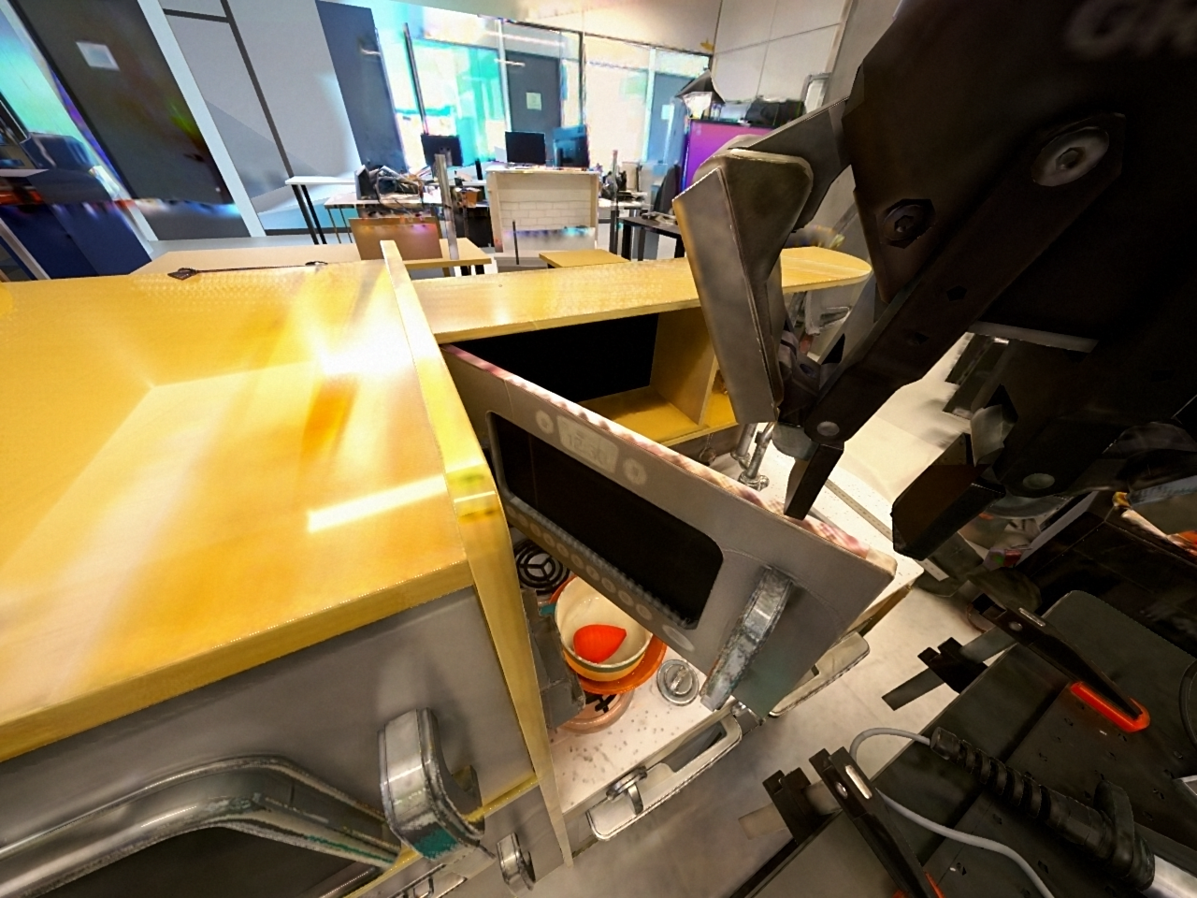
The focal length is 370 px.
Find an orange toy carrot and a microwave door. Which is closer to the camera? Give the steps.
Orange toy carrot: at (593, 650), depth ~ 46.3 cm
Microwave door: at (814, 581), depth ~ 16.3 cm
Comparison: 16.3 < 46.3
Answer: microwave door
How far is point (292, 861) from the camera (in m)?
0.16
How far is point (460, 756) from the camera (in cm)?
18.4
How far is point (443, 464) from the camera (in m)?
0.10
